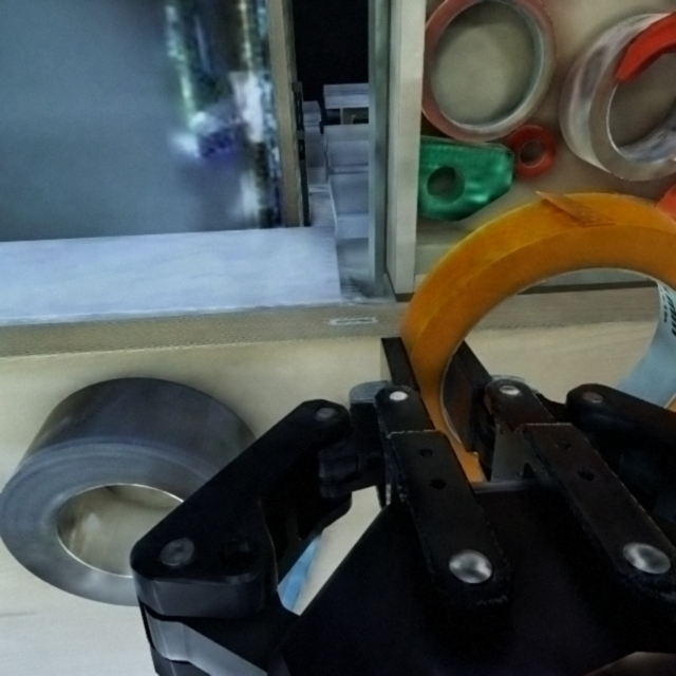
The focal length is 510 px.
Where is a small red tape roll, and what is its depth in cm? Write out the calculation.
Position in the image: (525, 136)
Opposite edges: (524, 125), (539, 174)
Apparent size = sqrt((539 - 524)^2 + (174 - 125)^2) = 51 px
True size: about 3.5 cm
Depth = focal length * true size / apparent size = 510 * 3.5 / 51 = 35.0 cm
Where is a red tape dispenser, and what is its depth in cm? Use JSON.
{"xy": [586, 75], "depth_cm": 31.8}
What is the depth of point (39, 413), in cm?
28.4
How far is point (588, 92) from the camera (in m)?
0.312
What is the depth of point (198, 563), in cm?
8.0
